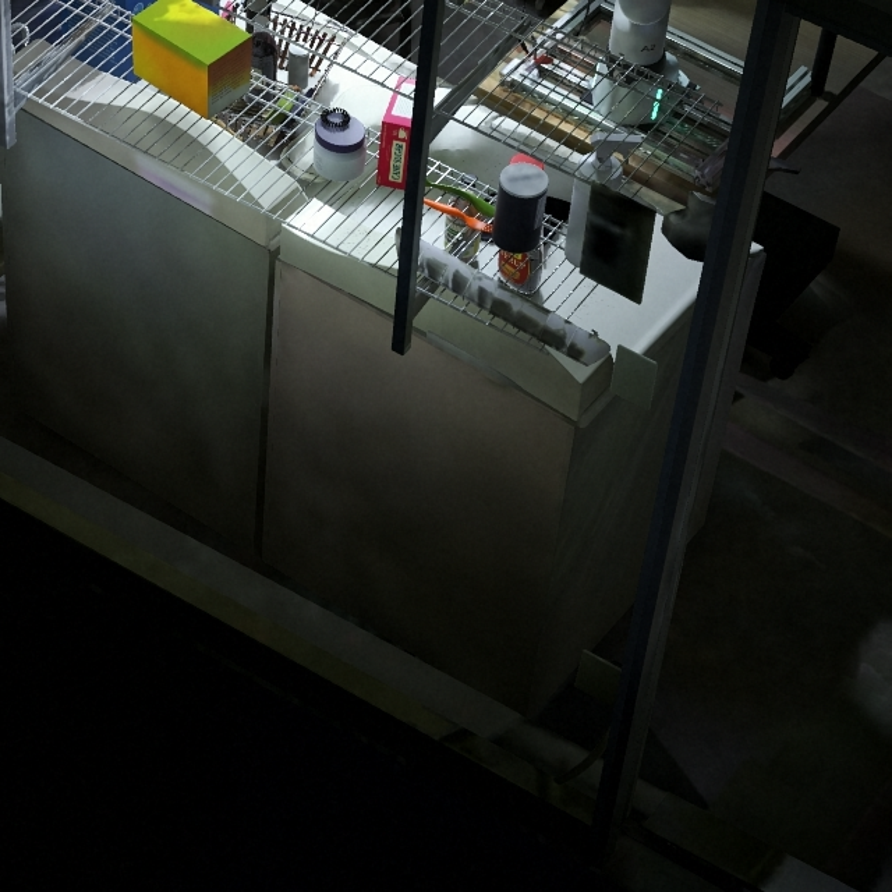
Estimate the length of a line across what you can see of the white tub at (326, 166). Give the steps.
Real size ≈ 8.9 cm
Edges: (313, 159), (364, 161)
Size in pixels = sqrt((364 - 313)^2 + (161 - 159)^2) = 51 px
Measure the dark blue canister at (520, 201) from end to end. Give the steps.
Real size ≈ 15.7 cm
Edges: (513, 253), (526, 163)
Size in pixels = sqrt((526 - 513)^2 + (253 - 163)^2) = 91 px
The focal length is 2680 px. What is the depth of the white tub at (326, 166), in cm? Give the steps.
Distance from the camera = focal length * real size / size in pixels = 2680 * 8.9 / 51 = 467.7 cm
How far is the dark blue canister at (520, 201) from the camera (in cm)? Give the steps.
Distance from the camera = focal length * real size / size in pixels = 2680 * 15.7 / 91 = 462.4 cm
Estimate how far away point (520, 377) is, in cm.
478.9
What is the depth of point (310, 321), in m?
5.056
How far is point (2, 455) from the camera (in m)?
5.755
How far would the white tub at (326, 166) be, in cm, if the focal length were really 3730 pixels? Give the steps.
Distance from the camera = focal length * real size / size in pixels = 3730 * 8.9 / 51 = 650.9 cm
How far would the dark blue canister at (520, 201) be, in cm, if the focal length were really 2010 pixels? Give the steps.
Distance from the camera = focal length * real size / size in pixels = 2010 * 15.7 / 91 = 346.8 cm
